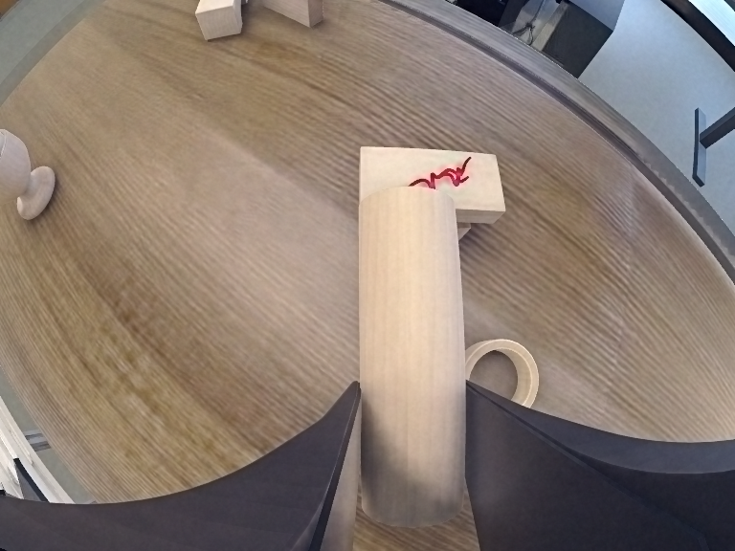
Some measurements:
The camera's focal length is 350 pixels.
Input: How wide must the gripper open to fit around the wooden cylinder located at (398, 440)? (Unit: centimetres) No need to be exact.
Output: 3
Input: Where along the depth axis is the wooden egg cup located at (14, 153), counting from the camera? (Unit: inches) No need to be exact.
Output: 5
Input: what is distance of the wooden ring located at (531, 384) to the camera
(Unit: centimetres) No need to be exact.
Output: 15
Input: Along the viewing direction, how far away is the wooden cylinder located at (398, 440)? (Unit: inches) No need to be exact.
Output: 3
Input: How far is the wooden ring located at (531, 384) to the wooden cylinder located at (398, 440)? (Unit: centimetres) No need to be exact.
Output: 10
